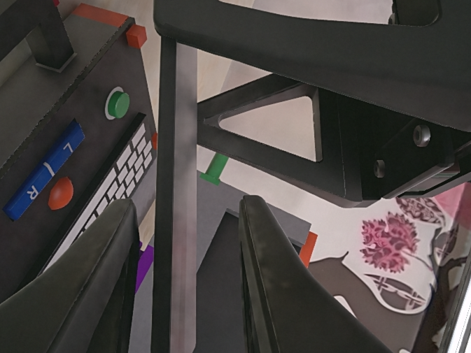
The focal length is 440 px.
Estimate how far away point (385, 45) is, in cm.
8.8
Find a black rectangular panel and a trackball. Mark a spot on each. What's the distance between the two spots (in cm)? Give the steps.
Black rectangular panel: at (176, 108), depth ≈ 10.3 cm
Trackball: at (61, 200), depth ≈ 25.4 cm
Difference across the image ≈ 8.7 cm
Depth difference = 25.4 − 10.3 = 15.1 cm
Straight-line distance = √(difference across the image² + depth difference²) = √(8.7² + 15.1²) = 17.4 cm
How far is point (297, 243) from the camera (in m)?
0.377
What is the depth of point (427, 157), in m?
0.135
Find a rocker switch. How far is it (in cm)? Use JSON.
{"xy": [27, 191], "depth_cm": 22.3}
